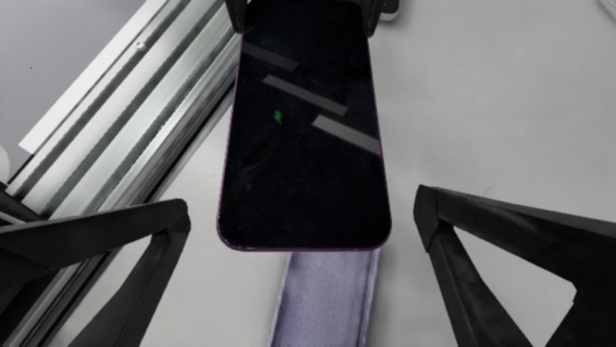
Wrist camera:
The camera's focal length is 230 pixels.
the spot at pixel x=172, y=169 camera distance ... 9.1 inches
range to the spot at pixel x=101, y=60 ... 8.5 inches
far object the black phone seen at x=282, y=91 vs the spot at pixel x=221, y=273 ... the spot at pixel x=221, y=273
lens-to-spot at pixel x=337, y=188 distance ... 3.8 inches
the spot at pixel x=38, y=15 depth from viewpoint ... 8.8 inches
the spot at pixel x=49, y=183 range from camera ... 7.7 inches
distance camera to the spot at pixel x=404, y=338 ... 7.6 inches
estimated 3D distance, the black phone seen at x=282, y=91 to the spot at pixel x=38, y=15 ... 11.8 inches
